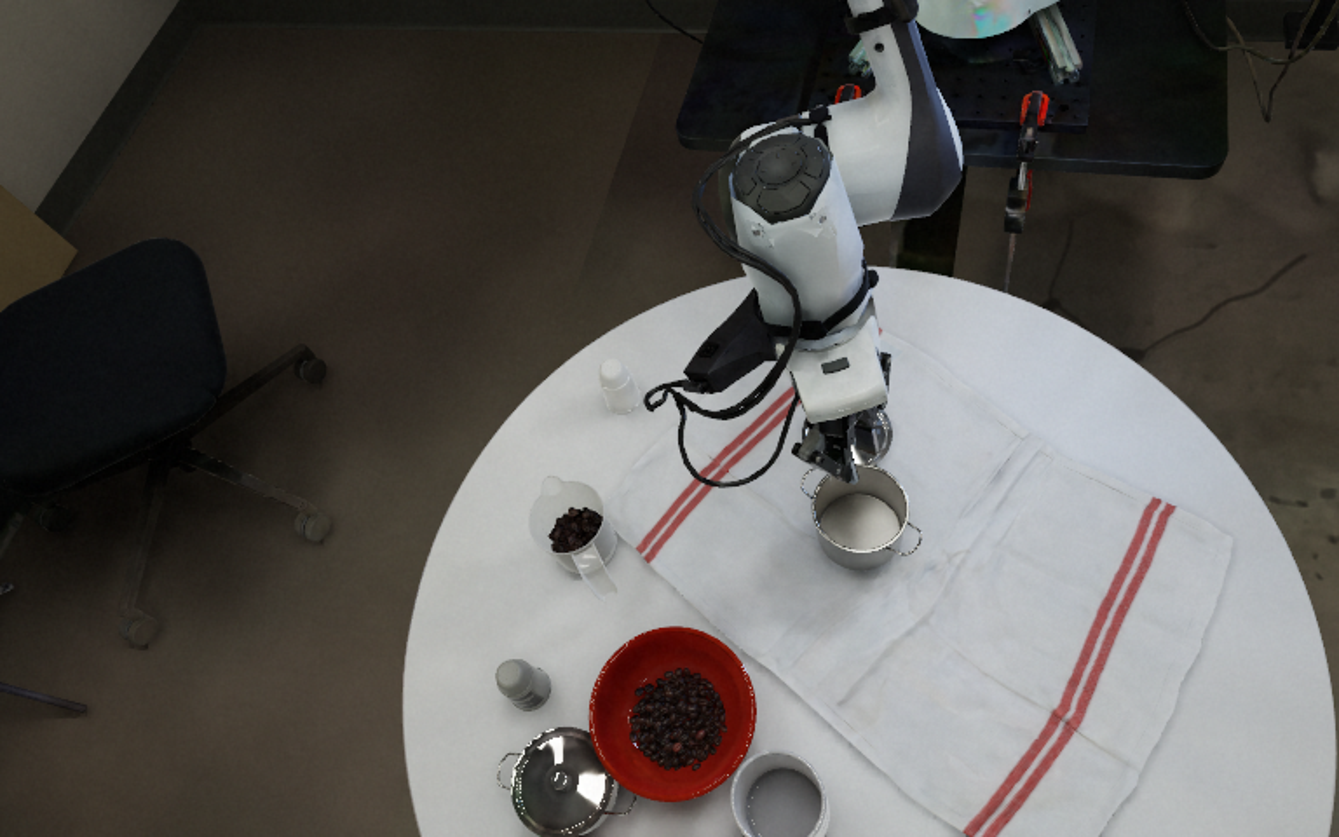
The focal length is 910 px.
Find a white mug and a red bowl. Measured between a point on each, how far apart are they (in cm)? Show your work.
White mug: at (764, 778), depth ≈ 87.0 cm
Red bowl: at (625, 679), depth ≈ 91.7 cm
Gap across the image ≈ 15.8 cm
Depth gap = 91.7 − 87.0 = 4.7 cm
Total distance = √(gap across the image² + depth gap²) = √(15.8² + 4.7²) = 16.5 cm
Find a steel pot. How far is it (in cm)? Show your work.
Pixel: (876, 529)
Edge pixels: (816, 529), (906, 494)
Size in pixels = √((906 − 816)² + (529 − 494)²) = 97 px
Actual size ≈ 9.8 cm
Depth = focal length × actual size ÷ size in pixels = 910 × 9.8 ÷ 97 = 91.9 cm
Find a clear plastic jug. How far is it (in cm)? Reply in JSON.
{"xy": [598, 581], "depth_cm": 94.5}
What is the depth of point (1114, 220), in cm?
196.0
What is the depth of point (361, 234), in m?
2.354
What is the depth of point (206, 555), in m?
1.979
